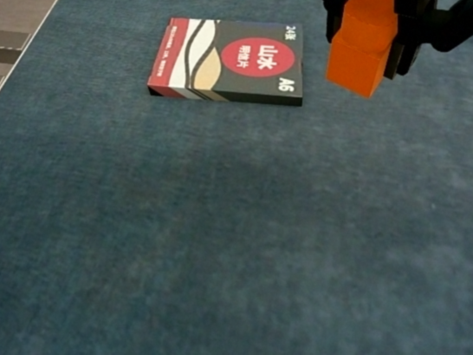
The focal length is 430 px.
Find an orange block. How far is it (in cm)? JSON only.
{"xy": [356, 42], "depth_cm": 24.6}
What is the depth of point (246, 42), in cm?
46.1
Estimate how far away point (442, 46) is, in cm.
22.7
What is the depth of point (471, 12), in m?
0.203
